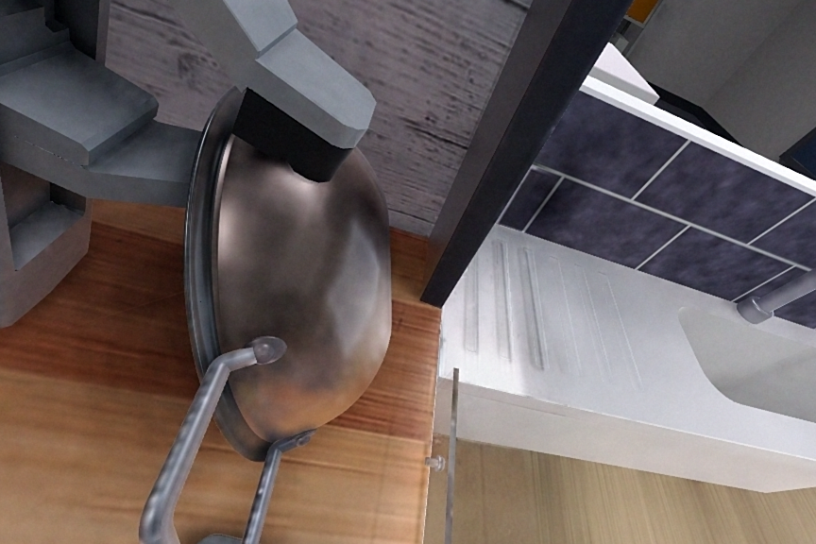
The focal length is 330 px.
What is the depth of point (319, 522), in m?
0.10
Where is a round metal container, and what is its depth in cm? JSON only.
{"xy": [280, 324], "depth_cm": 5.9}
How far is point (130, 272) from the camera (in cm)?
13.0
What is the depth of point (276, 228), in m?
0.06
